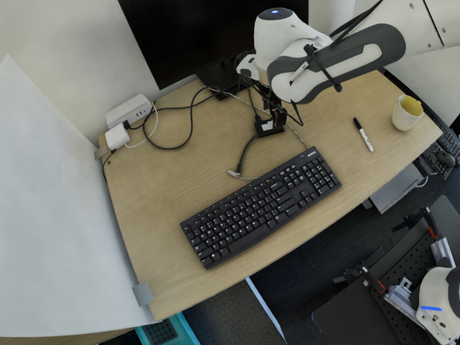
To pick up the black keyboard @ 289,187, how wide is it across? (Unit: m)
0.144 metres

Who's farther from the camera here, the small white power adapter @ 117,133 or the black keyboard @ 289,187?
the small white power adapter

